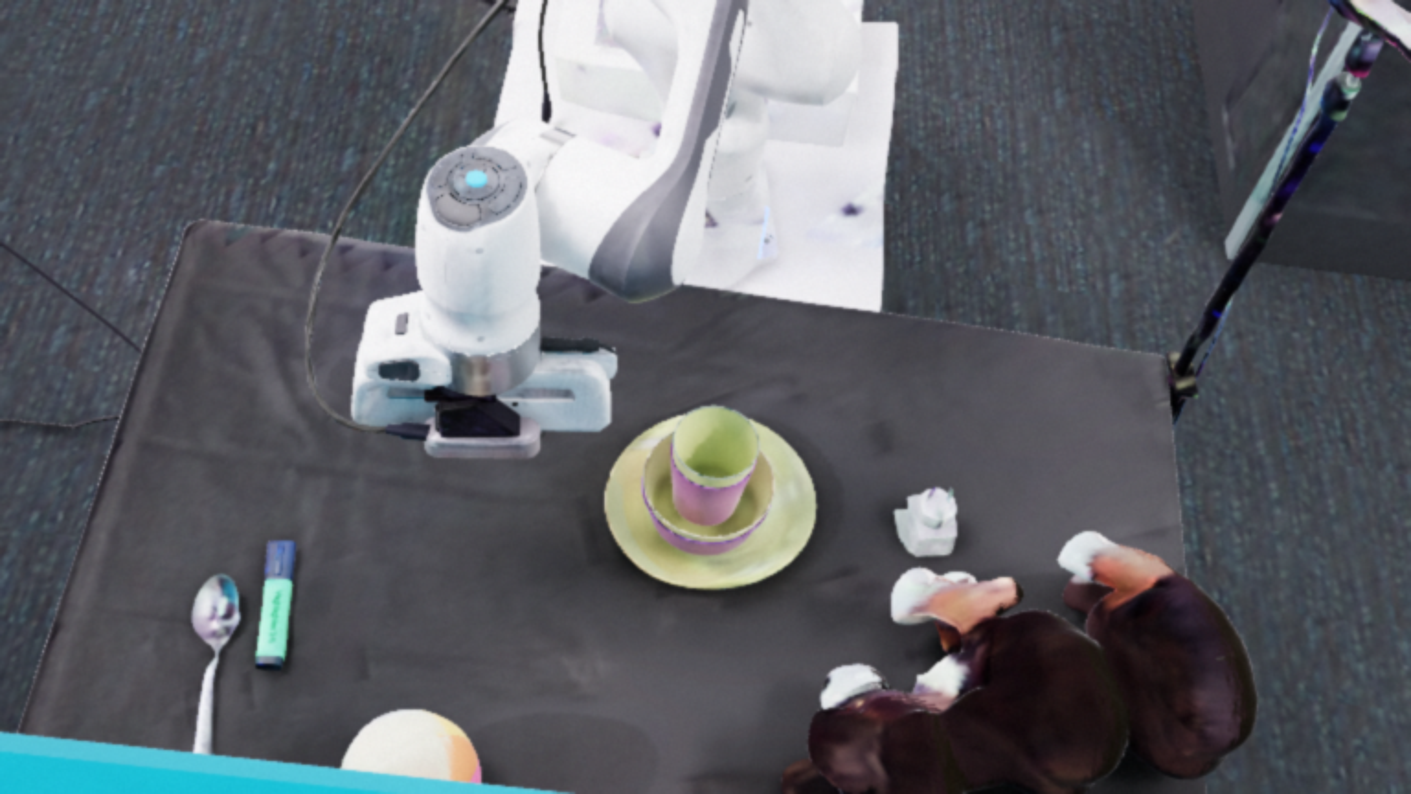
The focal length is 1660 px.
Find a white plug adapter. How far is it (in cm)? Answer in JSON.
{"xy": [928, 537], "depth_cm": 150.7}
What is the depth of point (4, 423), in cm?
214.7
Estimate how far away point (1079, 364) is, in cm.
167.6
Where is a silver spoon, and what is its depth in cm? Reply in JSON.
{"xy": [212, 600], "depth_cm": 141.3}
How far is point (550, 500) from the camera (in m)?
1.516
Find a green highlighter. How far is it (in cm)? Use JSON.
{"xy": [280, 616], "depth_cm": 140.5}
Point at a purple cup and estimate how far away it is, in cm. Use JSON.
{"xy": [704, 500], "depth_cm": 144.6}
